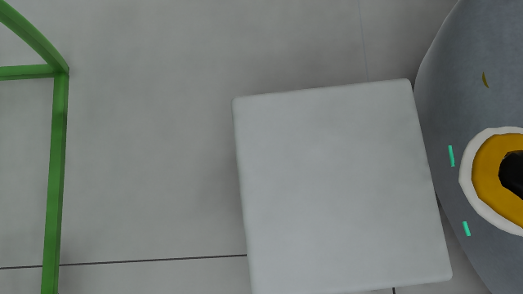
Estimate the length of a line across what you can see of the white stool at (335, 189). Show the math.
Physical size ≈ 22.7 cm
Endpoints: (241, 200), (432, 179)
Size in pixels = sqrt((432 - 241)^2 + (200 - 179)^2) = 192 px
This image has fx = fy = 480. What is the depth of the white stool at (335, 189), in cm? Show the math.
Distance from the camera = focal length * physical size / size in pixels = 480 * 22.7 / 192 = 56.8 cm
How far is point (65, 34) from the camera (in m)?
0.831
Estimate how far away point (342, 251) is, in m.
0.550
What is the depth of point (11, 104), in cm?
79.5
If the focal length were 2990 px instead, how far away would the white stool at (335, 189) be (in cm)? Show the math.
Distance from the camera = focal length * physical size / size in pixels = 2990 * 22.7 / 192 = 353.5 cm
